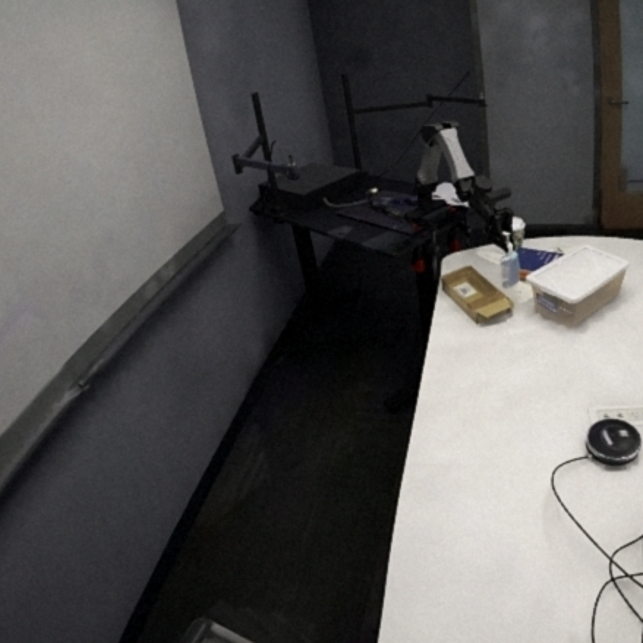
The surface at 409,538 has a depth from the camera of 968 mm.
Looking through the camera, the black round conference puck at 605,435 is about 1012 mm away.
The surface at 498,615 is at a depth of 775 mm.
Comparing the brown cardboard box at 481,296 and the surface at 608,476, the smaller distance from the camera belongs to the surface at 608,476.
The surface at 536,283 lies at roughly 1449 mm from the camera.
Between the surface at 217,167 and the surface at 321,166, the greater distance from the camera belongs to the surface at 321,166.
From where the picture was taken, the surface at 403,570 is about 907 mm away.
